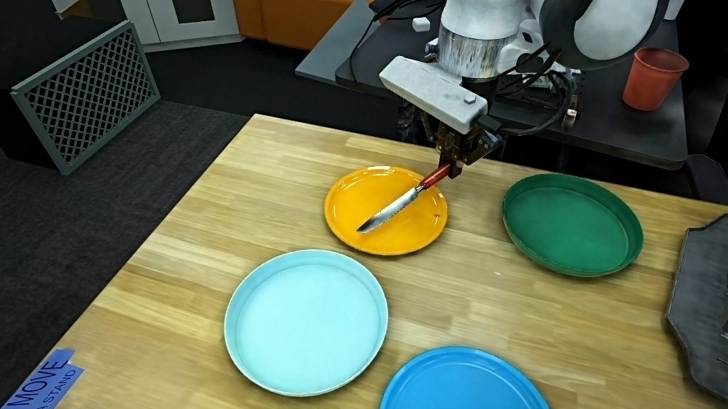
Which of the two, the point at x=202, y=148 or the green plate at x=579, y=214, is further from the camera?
I think the point at x=202, y=148.
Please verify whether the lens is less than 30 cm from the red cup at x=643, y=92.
no
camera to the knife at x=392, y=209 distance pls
61.5 cm from the camera.
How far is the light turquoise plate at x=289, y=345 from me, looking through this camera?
I'd estimate 50.2 cm.
